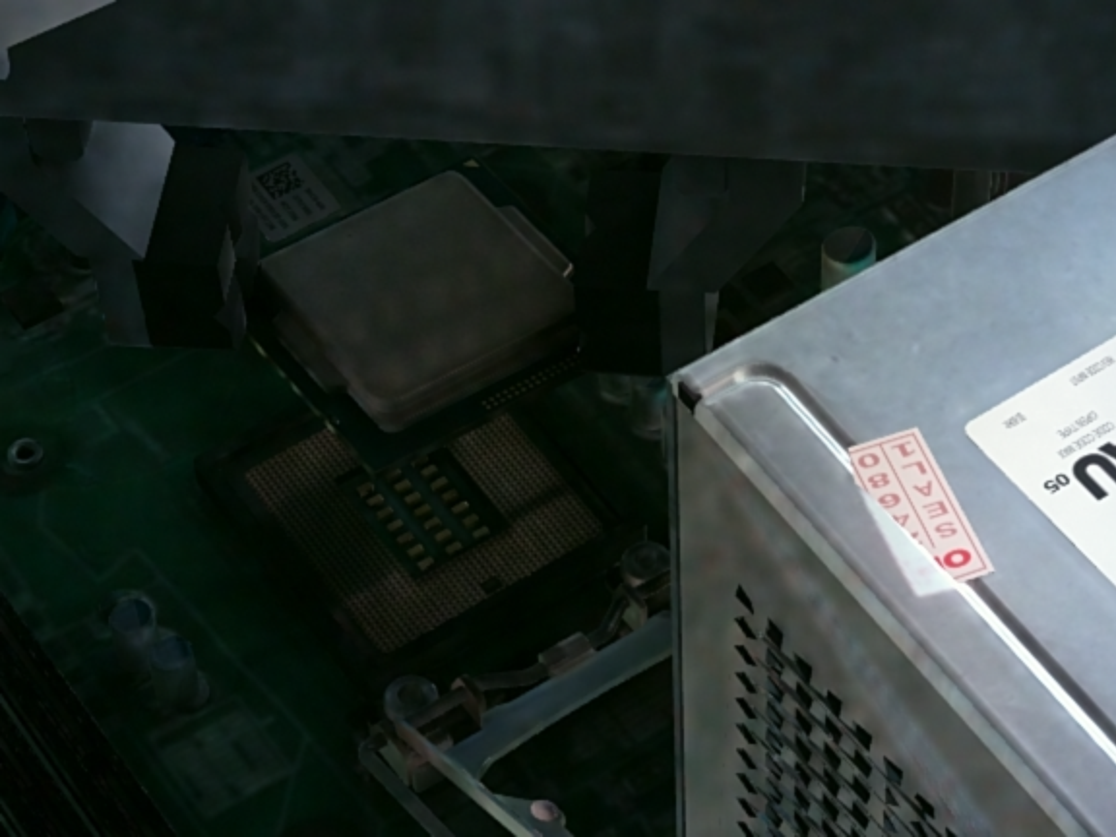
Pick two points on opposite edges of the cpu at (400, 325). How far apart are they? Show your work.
True span: about 3.8 cm
Endpoints: (288, 383), (564, 242)
Apparent span = sqrt((564 - 288)^2 + (383 - 242)^2) = 310 px
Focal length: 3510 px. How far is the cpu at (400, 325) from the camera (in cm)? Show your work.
Depth = focal length * true span / apparent span = 3510 * 3.8 / 310 = 43.0 cm
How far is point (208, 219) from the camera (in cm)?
39.1
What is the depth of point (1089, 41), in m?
0.335
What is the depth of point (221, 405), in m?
0.465
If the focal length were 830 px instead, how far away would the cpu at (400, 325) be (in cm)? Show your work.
Depth = focal length * true span / apparent span = 830 * 3.8 / 310 = 10.2 cm
